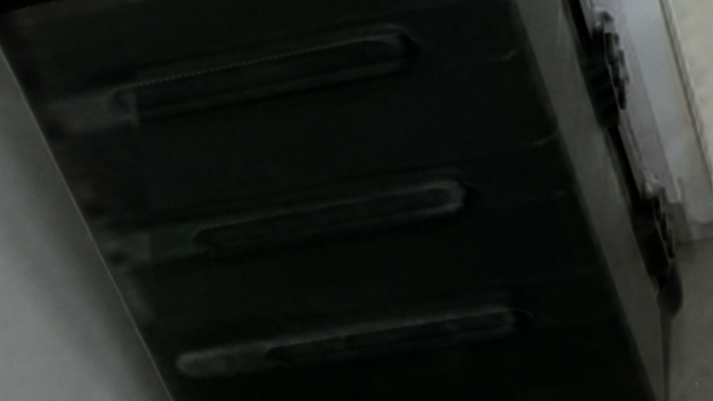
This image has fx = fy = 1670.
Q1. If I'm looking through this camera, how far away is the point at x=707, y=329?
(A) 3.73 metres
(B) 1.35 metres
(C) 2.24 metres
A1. (C) 2.24 metres

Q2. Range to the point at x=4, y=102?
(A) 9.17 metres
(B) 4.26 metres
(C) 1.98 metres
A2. (C) 1.98 metres

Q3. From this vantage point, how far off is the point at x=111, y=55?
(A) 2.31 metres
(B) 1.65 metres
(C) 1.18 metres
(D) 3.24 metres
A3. (B) 1.65 metres

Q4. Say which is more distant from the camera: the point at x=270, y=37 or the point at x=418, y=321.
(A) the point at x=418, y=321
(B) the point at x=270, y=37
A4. (A) the point at x=418, y=321

